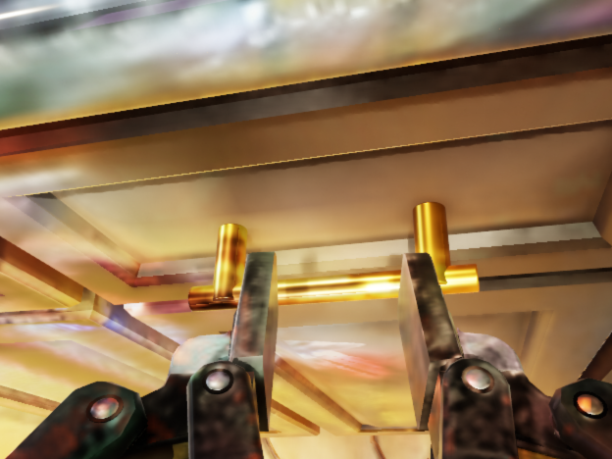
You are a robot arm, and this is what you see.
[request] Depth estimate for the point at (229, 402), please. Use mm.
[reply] Approximately 102 mm.
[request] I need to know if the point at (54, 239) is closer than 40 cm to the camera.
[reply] Yep.
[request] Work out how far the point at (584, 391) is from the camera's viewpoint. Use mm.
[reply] It's about 103 mm away.
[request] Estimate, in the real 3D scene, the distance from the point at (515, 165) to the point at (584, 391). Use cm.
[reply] My estimate is 11.1 cm.
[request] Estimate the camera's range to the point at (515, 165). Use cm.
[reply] I'd estimate 19.9 cm.
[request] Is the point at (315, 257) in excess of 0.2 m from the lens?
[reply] Yep.
